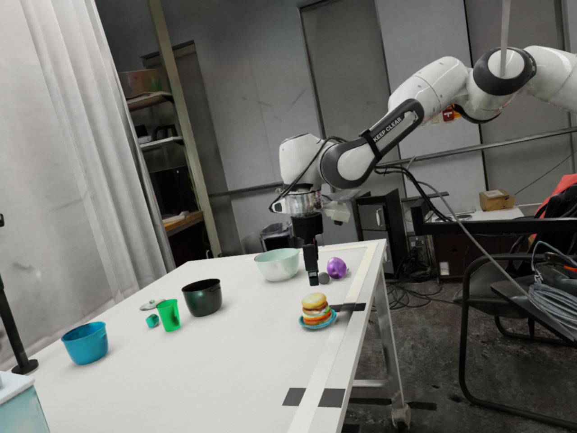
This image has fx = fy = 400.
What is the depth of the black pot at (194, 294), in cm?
117.8
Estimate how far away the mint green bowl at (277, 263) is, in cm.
135.2
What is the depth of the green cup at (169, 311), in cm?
117.4
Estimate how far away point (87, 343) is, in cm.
100.9
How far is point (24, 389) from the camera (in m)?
0.552
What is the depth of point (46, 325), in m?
1.334
